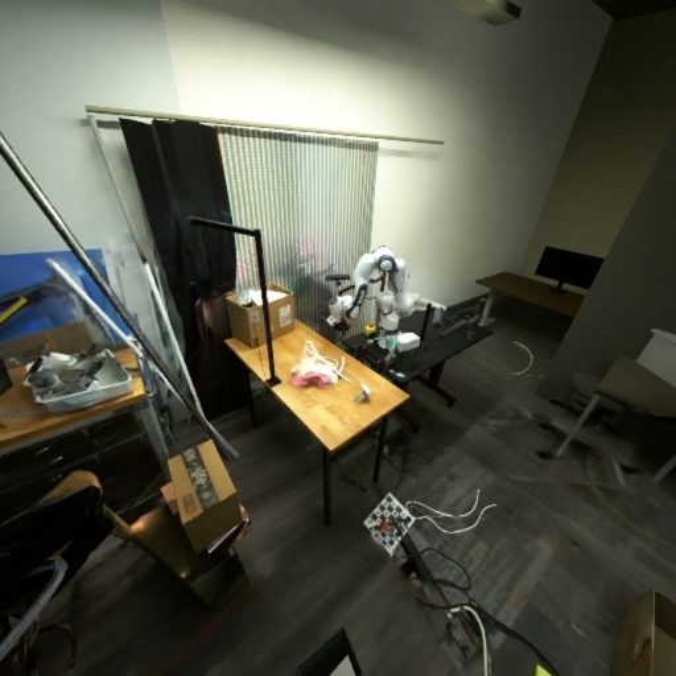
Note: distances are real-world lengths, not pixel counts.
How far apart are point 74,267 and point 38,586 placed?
1.499 meters

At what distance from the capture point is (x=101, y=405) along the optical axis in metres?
1.426

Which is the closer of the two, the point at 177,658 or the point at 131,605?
the point at 177,658

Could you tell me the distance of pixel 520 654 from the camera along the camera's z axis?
1.443m

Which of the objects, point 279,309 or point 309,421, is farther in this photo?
point 279,309

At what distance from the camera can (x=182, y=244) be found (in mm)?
1861

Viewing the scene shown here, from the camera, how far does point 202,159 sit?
69.44 inches

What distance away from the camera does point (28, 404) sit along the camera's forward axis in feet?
4.637

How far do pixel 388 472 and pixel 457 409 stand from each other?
1028 mm

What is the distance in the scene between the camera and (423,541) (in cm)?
185.1

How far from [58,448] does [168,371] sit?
562 mm

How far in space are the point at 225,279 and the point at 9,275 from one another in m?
1.083

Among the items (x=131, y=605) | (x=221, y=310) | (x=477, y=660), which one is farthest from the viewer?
(x=221, y=310)

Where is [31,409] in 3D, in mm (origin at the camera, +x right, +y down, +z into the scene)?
(-1446, 339, 1387)

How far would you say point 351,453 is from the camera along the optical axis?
238.4cm

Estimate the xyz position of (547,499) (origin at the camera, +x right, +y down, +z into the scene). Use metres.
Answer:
(1.507, 1.165, 2.120)

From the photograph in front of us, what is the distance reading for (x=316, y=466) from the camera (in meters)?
2.269

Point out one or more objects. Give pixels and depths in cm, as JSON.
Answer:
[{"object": "closed cardboard box", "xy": [198, 508], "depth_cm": 118.7}, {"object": "pale peach cloth bag", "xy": [306, 355], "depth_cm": 184.4}, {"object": "headset", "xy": [398, 350], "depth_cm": 194.7}]
